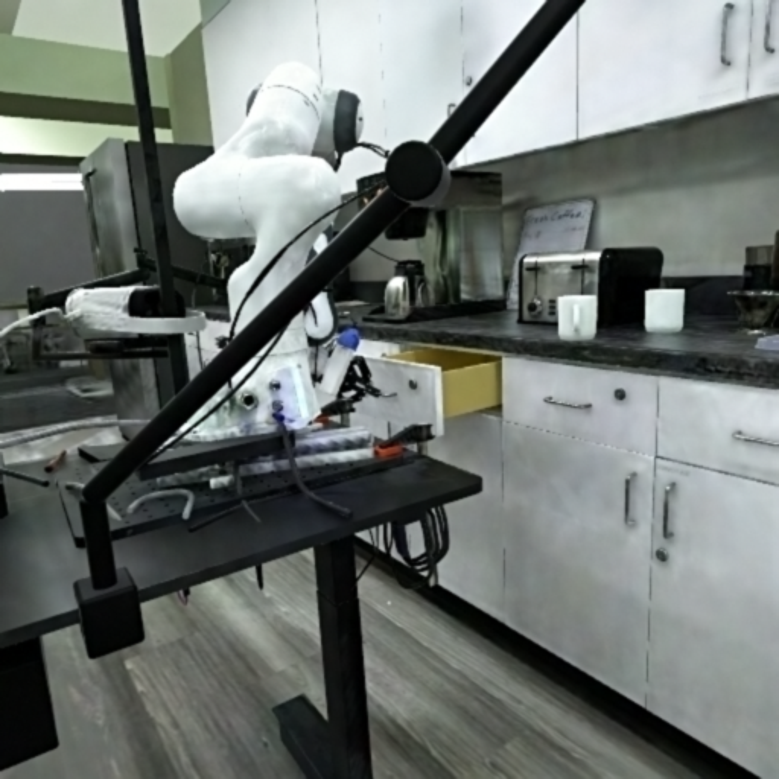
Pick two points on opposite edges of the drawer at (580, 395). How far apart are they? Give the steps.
Actual span: about 16.2 cm
Edge pixels: (575, 438), (584, 365)
Span in the image = sqrt((584 - 575)^2 + (438 - 365)^2) = 74 px
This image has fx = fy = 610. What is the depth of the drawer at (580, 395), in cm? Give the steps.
Distance = focal length * actual span / span in the image = 610 * 16.2 / 74 = 133.5 cm
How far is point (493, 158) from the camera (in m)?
1.737
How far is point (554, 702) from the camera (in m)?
1.463
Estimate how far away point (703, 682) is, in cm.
115.9
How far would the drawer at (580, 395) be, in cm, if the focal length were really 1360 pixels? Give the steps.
Distance = focal length * actual span / span in the image = 1360 * 16.2 / 74 = 297.7 cm
